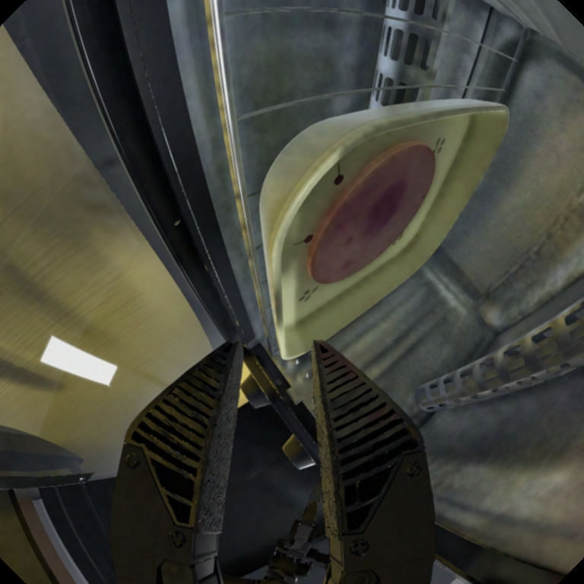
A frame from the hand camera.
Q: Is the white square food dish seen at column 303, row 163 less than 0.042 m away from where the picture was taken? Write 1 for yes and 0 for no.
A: 0
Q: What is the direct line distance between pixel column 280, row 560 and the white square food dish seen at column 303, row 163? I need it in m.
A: I get 0.753 m.
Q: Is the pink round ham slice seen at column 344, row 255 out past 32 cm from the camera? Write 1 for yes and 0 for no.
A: 0
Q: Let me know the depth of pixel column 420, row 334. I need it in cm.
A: Its depth is about 23.5 cm.
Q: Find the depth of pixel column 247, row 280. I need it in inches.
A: Approximately 5.9 in.
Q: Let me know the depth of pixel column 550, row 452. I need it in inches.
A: Pixel column 550, row 452 sits about 2.1 in away.
